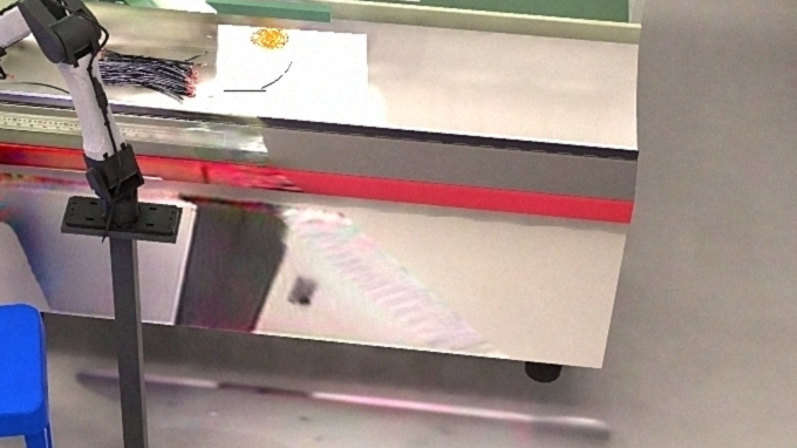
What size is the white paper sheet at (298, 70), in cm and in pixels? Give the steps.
Physical size ≈ 29.7 cm
Edges: (216, 65), (366, 75)
Size in pixels = √((366 - 216)² + (75 - 65)²) = 150 px
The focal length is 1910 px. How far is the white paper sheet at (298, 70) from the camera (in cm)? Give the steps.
Distance from the camera = focal length × physical size / size in pixels = 1910 × 29.7 / 150 = 378.2 cm
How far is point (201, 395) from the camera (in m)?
4.11
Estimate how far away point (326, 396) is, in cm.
410.5
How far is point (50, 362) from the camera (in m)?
4.17
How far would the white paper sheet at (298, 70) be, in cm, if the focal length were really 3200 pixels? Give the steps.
Distance from the camera = focal length × physical size / size in pixels = 3200 × 29.7 / 150 = 633.6 cm
